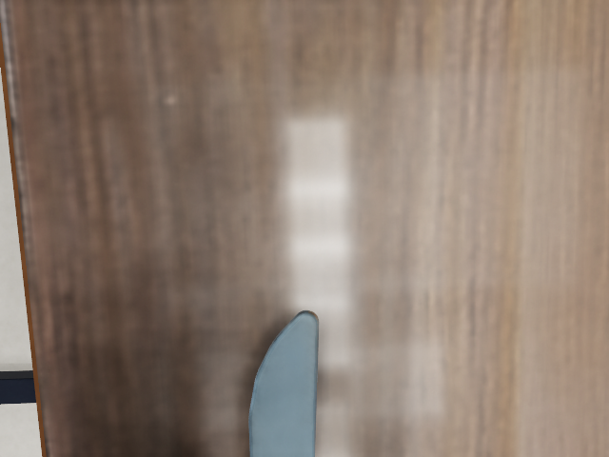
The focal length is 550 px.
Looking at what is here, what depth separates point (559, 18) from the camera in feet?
0.451

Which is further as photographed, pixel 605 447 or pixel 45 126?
pixel 605 447

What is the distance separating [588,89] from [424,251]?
58 millimetres

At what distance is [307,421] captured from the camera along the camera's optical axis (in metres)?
0.144

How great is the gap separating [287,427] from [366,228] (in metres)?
0.056

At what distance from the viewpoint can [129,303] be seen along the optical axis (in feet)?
0.461

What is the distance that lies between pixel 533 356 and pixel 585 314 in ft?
0.059

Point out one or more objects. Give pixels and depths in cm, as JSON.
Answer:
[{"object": "light blue knife", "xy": [270, 427], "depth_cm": 14.4}]

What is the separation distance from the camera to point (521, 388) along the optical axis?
150mm

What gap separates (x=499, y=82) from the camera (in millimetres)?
139

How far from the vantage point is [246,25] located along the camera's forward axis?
0.133 meters

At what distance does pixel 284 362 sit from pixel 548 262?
0.243 feet

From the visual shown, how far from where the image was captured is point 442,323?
5.75 inches

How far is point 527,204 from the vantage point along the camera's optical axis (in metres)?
0.143

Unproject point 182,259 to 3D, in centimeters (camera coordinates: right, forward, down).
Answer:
(-3.1, 14.0, 0.8)

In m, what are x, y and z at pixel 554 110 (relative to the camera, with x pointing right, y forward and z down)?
(0.064, 0.141, -0.030)
